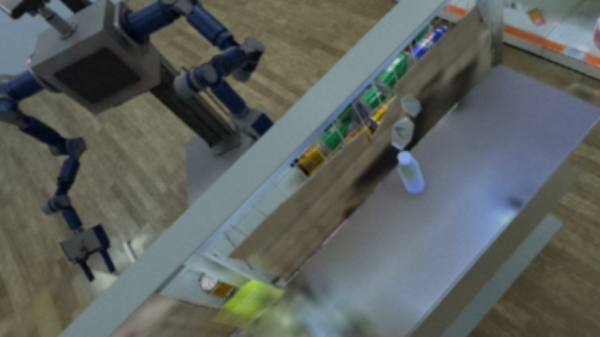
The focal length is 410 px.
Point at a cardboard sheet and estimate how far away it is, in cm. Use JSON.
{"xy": [325, 196], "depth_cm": 98.7}
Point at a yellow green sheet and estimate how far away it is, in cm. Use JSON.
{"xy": [249, 301], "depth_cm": 93.7}
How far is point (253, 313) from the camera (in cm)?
99.6
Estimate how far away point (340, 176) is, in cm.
98.5
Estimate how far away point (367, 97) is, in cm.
112.8
